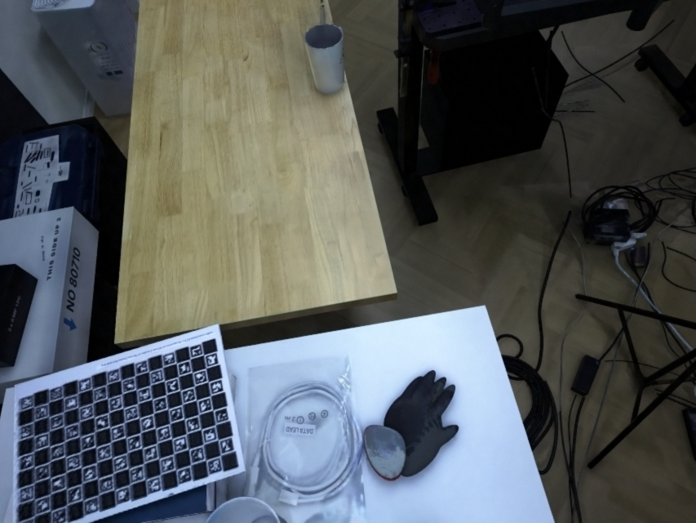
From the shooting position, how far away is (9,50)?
5.427ft

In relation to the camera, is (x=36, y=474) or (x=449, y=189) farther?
(x=449, y=189)

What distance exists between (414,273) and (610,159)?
890 mm

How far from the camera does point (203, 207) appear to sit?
98.8 centimetres

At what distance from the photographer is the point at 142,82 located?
118.6 centimetres

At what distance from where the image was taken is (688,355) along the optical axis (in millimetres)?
1143

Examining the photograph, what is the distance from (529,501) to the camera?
0.649 m

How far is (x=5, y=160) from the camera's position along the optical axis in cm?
139.5

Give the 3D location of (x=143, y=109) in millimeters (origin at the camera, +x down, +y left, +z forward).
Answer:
(-360, 484, 1141)

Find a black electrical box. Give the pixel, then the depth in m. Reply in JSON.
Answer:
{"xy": [614, 227], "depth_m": 1.573}

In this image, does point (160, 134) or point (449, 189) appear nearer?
point (160, 134)

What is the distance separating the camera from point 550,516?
63.8cm

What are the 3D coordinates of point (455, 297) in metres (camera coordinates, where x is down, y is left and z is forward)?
(0.117, -0.358, 1.577)

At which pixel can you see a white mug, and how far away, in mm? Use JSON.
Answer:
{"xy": [321, 51], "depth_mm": 1006}

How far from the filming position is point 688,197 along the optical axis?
1.679 meters

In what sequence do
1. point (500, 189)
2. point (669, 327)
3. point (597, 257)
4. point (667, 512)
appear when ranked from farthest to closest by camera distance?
point (500, 189), point (597, 257), point (669, 327), point (667, 512)

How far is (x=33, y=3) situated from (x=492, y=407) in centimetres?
200.9

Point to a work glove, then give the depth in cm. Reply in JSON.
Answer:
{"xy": [405, 422], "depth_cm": 69.1}

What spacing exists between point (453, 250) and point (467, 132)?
397 mm

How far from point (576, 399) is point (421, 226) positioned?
745 mm

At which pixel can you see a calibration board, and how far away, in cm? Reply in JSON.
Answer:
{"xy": [138, 441], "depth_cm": 64.7}
